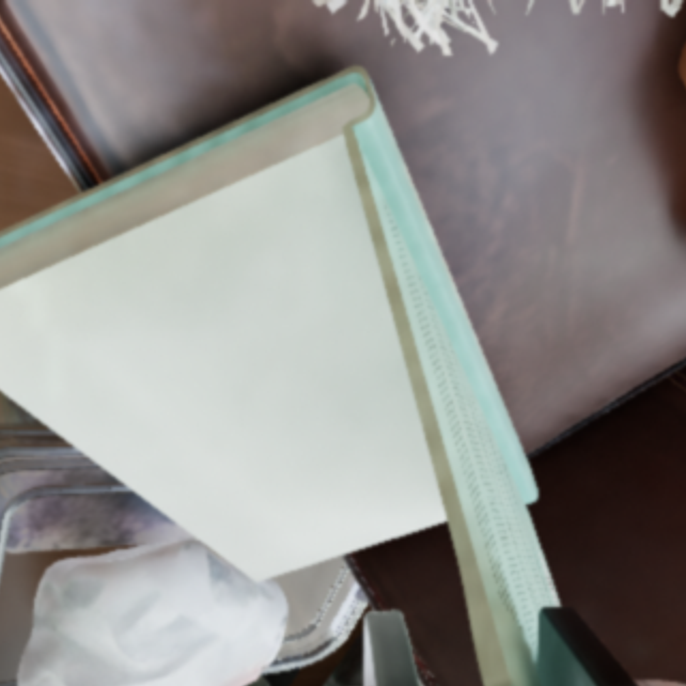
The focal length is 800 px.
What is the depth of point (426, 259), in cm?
25.0
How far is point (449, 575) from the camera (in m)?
0.468
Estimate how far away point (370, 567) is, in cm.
48.5
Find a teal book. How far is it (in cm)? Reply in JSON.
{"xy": [270, 259], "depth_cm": 24.4}
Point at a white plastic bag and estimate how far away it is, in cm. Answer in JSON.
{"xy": [131, 676], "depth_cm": 61.5}
